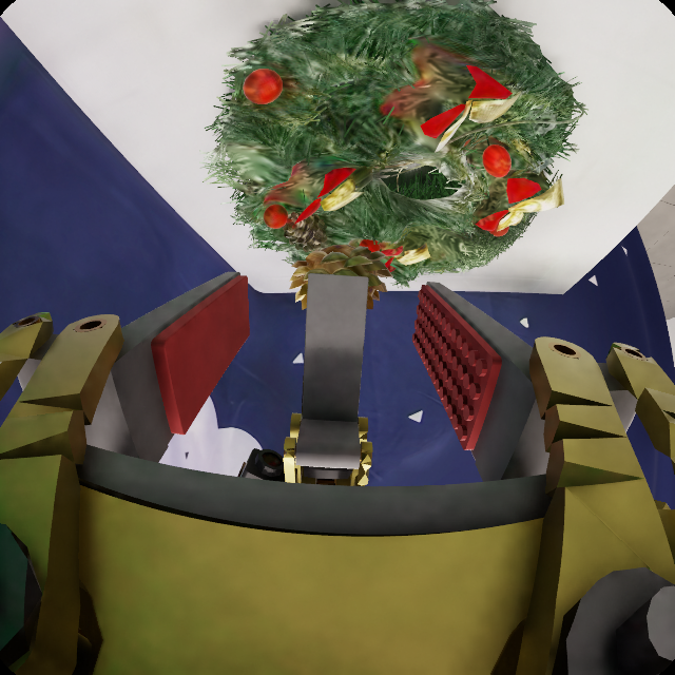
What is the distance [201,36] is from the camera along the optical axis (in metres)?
0.144

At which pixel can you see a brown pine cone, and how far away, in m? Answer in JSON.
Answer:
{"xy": [363, 258], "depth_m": 0.126}

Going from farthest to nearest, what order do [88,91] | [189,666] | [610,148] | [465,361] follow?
[610,148]
[88,91]
[465,361]
[189,666]

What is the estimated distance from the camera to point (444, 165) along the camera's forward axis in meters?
0.204

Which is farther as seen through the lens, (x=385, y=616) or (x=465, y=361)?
(x=465, y=361)

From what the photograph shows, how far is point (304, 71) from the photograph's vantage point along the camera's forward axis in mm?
135

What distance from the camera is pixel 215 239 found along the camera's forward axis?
16.99 inches

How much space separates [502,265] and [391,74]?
15.20 inches

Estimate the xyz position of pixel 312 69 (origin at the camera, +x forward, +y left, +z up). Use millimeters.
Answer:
(133, 14, 147)

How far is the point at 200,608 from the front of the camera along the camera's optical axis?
13 millimetres

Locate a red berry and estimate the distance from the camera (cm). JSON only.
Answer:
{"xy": [264, 82], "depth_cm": 13.6}

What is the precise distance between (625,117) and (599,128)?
31mm

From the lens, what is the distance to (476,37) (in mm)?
98

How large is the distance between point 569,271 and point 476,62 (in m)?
0.447

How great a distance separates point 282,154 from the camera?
191mm

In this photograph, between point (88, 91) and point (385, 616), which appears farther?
point (88, 91)

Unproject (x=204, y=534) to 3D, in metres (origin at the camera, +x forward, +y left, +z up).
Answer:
(0.019, 0.010, -0.014)

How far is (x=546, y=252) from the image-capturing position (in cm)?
39.5

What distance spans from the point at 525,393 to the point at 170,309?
0.231ft
